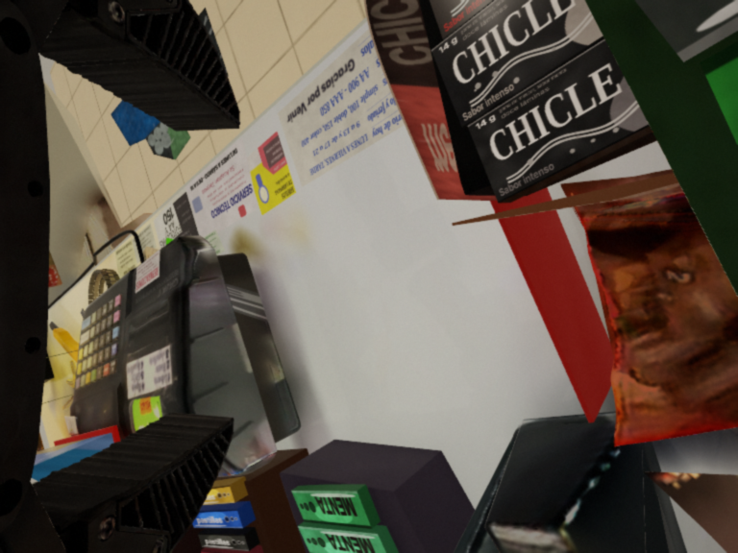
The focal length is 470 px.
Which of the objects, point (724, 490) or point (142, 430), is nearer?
point (142, 430)

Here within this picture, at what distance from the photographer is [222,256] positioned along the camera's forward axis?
17.89 inches

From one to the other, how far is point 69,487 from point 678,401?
0.22m

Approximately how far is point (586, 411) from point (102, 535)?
185 millimetres

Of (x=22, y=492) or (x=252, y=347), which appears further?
(x=252, y=347)

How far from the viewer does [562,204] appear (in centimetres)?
14.6

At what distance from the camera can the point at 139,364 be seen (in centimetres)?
41.9

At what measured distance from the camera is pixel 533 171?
0.524ft

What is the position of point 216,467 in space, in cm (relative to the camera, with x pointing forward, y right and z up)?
(16.0, -5.2, -6.5)

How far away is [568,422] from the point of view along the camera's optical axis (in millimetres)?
284

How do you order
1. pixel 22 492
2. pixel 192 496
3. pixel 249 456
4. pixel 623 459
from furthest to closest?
pixel 249 456
pixel 623 459
pixel 192 496
pixel 22 492

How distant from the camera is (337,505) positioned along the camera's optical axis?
0.33m

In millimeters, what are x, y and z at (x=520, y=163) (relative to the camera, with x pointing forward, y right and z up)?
(162, 52, 39)

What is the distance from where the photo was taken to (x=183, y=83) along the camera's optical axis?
0.14 metres

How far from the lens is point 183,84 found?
13.6 centimetres

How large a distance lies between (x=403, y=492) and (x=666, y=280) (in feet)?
0.69

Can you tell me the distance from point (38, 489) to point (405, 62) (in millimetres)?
190
